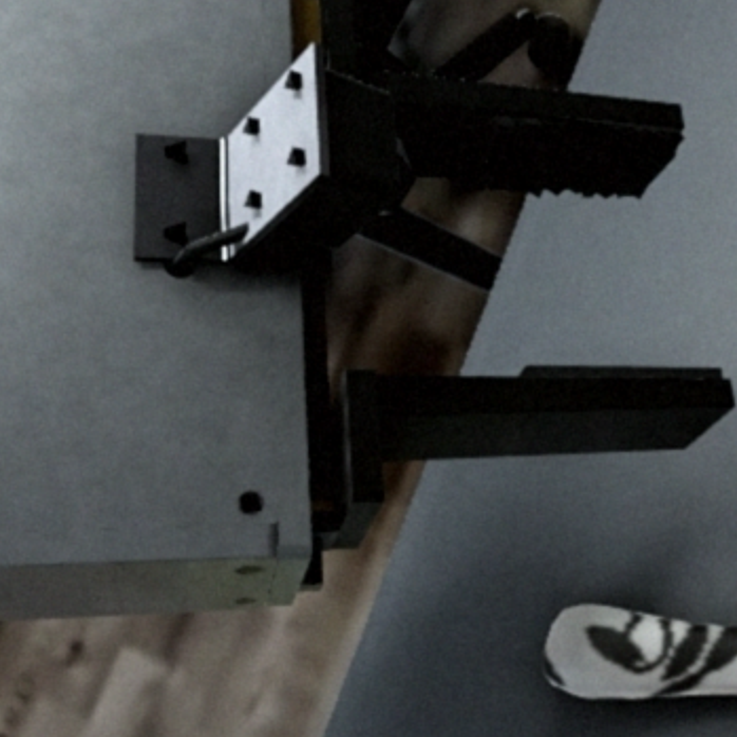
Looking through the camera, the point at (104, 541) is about 198 mm away.
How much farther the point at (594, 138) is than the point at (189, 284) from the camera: 45 mm.
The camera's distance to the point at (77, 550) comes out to 197 mm.
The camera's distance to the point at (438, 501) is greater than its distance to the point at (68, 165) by 175 mm.
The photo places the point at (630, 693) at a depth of 327 mm.
